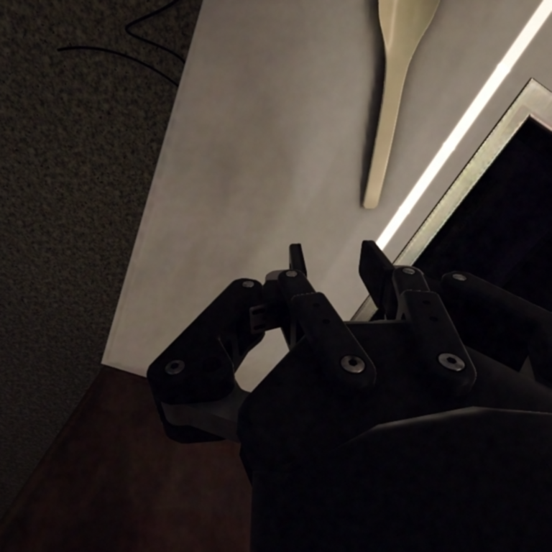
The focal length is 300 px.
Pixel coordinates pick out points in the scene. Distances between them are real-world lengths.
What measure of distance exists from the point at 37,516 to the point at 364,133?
1.121ft

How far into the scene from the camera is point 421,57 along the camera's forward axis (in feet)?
0.612

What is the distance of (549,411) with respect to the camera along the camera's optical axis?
70mm

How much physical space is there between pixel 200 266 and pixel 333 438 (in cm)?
20.9

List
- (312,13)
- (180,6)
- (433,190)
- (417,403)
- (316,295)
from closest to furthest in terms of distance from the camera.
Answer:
(417,403)
(316,295)
(312,13)
(433,190)
(180,6)

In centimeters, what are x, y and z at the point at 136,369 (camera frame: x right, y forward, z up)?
(-14.7, 31.1, -9.8)

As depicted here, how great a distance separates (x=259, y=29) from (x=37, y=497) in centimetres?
34.1

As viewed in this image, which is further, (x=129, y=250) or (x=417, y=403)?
(x=129, y=250)

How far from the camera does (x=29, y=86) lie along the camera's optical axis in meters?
0.920

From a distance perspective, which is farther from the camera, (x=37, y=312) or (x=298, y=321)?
(x=37, y=312)

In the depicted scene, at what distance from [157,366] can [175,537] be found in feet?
0.732

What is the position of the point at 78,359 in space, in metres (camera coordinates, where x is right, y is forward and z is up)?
(-0.970, 1.457, -0.408)

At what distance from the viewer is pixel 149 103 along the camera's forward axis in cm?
94.6

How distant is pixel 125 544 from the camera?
20.6cm

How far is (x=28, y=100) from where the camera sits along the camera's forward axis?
939 mm

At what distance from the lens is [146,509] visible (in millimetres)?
227

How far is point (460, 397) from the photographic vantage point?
0.241ft

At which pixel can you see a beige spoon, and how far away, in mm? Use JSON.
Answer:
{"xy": [399, 29], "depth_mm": 177}
